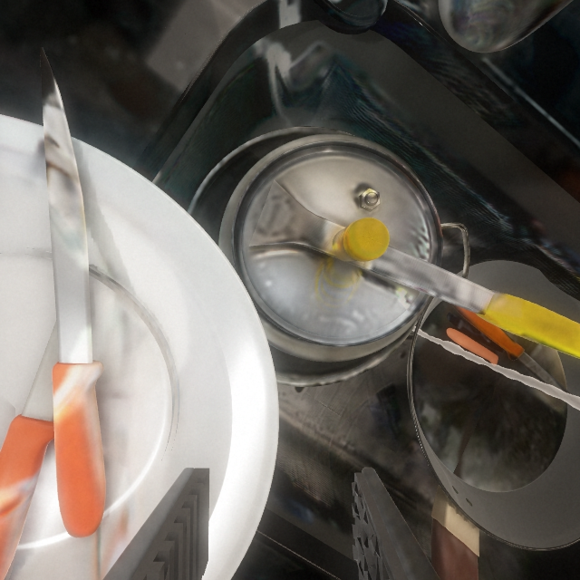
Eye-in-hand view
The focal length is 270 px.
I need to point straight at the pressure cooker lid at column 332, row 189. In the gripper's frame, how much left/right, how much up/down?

In the gripper's own frame, pointing the fingers straight at the pressure cooker lid at column 332, row 189 calls for a shift of 1.2 in to the right and 5.2 in up.

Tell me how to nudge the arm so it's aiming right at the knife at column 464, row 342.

Needs 7.9 in to the right and 0.5 in up to point at the knife at column 464, row 342.

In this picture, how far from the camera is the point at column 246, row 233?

7.3 in.

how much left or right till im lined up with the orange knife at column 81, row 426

Just about 3.3 in to the left.

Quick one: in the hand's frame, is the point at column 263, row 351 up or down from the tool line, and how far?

In the tool frame, the vertical correction needed to align with the point at column 263, row 351 is 1.4 in up.

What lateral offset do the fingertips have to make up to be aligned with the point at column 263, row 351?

For the point at column 263, row 351: 0.3 in to the left.

